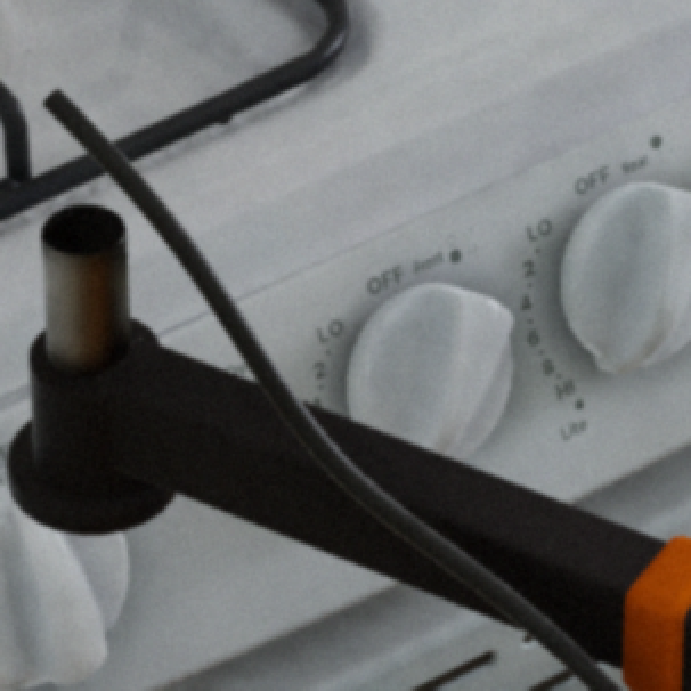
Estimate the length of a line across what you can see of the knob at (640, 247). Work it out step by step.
Actual size ≈ 5.1 cm
Opposite edges: (636, 369), (643, 182)
Size in pixels = √((643 − 636)² + (369 − 182)²) = 187 px
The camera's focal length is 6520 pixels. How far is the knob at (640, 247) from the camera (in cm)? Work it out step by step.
Depth = focal length × actual size ÷ size in pixels = 6520 × 5.1 ÷ 187 = 177.8 cm
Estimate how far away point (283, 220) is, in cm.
173.4
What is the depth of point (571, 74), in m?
1.782
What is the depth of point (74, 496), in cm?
132.8
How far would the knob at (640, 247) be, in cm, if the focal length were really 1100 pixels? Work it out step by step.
Depth = focal length × actual size ÷ size in pixels = 1100 × 5.1 ÷ 187 = 30.0 cm
